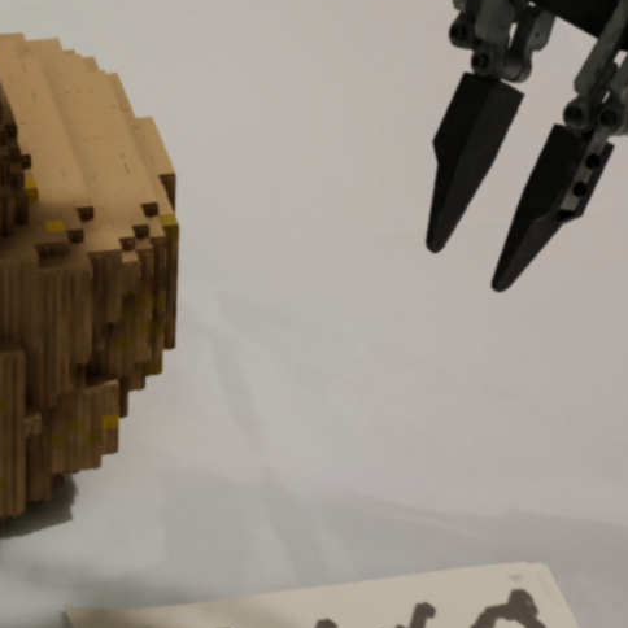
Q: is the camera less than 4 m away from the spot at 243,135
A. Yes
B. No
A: A
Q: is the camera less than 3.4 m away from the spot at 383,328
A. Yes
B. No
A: A
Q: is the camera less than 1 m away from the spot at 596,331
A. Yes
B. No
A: B
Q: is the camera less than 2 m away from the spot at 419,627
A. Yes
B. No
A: A
